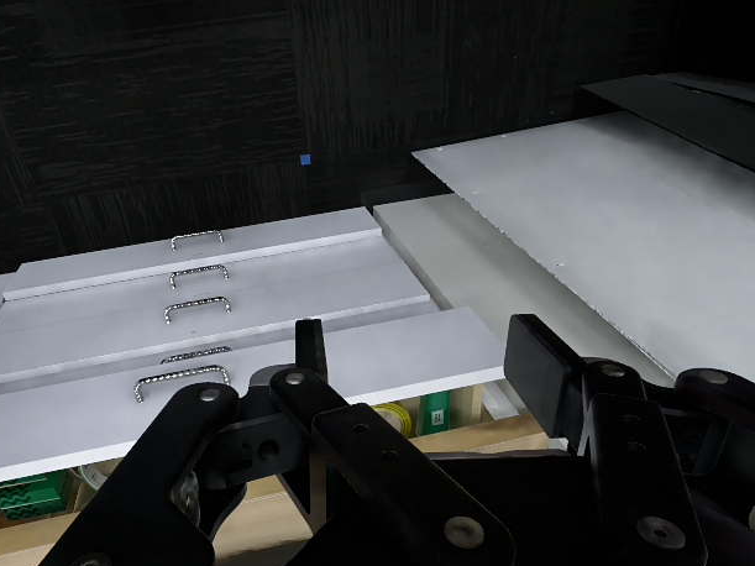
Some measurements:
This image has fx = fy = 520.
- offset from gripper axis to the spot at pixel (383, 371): Right: 2.2 in; down: 8.1 in.
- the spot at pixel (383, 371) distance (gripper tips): 17.3 in.
